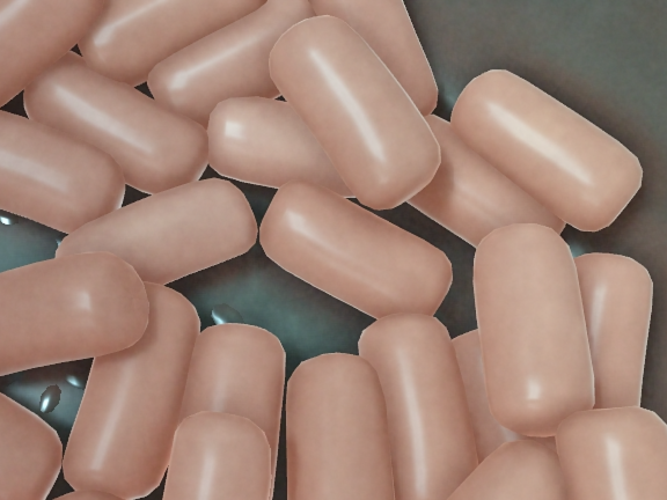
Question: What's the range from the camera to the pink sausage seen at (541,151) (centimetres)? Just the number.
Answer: 17.0

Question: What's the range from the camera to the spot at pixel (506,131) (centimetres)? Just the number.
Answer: 17.2

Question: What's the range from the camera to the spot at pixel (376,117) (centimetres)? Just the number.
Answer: 16.0

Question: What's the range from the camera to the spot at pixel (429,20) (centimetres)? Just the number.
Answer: 18.9

